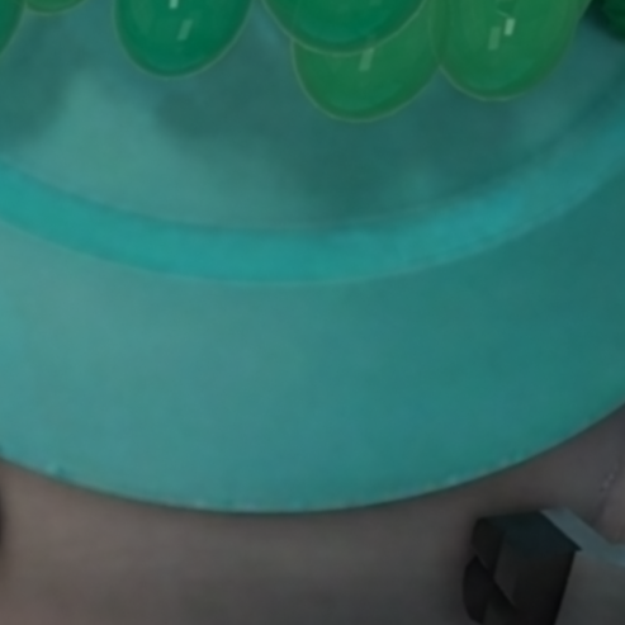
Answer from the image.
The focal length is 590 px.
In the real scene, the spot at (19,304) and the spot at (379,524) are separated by 6.3 centimeters, point to point.
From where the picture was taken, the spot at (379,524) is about 9.0 centimeters away.
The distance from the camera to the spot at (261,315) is 7.4 centimeters.
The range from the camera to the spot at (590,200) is 7.8 centimeters.
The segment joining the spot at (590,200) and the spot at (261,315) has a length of 4.9 centimeters.
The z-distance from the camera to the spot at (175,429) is 7.2 centimeters.
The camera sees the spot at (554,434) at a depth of 7.7 centimeters.
